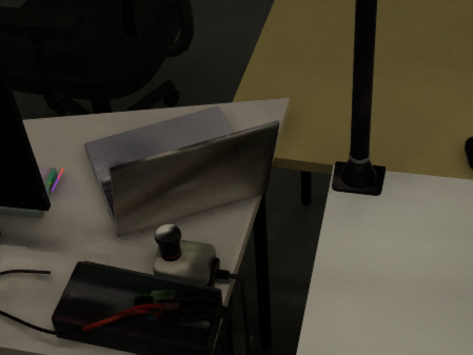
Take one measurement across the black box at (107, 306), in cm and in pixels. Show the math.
Actual span ≈ 11.6 cm
Endpoints: (99, 346), (116, 267)
Span in pixels = √((116 − 99)² + (346 − 267)²) = 81 px
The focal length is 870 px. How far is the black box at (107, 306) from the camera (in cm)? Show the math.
Depth = focal length × actual span ÷ span in pixels = 870 × 11.6 ÷ 81 = 124.6 cm
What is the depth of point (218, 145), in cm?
122.7
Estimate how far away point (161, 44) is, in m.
2.222
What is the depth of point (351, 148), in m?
1.318
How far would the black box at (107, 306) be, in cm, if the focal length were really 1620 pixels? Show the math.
Depth = focal length × actual span ÷ span in pixels = 1620 × 11.6 ÷ 81 = 232.0 cm
